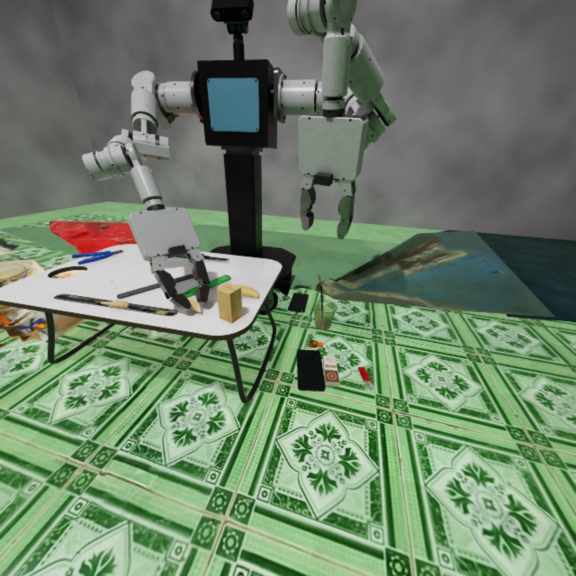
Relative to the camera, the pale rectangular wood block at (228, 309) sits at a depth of 26 inches.
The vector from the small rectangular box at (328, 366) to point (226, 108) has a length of 45 inches.
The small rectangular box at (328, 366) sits 40 inches from the camera.
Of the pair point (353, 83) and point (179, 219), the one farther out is point (179, 219).
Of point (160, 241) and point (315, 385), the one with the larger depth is point (315, 385).
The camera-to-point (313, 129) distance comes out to 22 inches.
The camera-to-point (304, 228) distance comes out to 29 inches.
